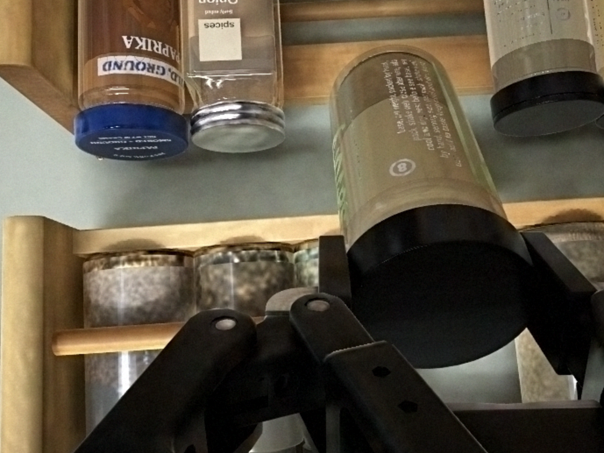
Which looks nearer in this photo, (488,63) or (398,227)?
(398,227)

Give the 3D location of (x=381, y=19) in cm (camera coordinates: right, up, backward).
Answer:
(4.5, 11.7, -33.7)

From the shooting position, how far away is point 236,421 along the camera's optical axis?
11.7 cm

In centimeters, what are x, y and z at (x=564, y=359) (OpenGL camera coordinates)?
(5.9, -3.0, -13.3)

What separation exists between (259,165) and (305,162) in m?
0.025

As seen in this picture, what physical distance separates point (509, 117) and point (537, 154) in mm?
62

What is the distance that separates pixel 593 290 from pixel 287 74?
8.91 inches

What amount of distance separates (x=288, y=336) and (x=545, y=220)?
0.175m

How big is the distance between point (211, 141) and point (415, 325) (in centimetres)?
16.2

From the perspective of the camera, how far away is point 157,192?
0.324 m

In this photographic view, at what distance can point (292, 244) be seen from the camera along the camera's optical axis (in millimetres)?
270

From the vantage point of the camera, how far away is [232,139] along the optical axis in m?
0.282

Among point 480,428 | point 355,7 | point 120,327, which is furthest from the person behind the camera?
point 355,7

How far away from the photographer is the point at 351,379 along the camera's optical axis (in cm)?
9.0

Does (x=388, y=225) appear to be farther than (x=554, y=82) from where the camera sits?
No

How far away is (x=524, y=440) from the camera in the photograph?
0.087 metres

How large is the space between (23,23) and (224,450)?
0.643ft

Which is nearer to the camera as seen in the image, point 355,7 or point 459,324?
point 459,324

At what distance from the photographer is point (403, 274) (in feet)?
0.460

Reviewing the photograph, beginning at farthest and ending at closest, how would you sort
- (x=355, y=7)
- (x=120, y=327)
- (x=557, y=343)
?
(x=355, y=7)
(x=120, y=327)
(x=557, y=343)

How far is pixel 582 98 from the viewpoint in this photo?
0.831 feet

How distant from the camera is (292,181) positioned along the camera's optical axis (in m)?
0.323

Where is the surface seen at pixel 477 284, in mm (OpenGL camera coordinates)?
(42, -14, -143)
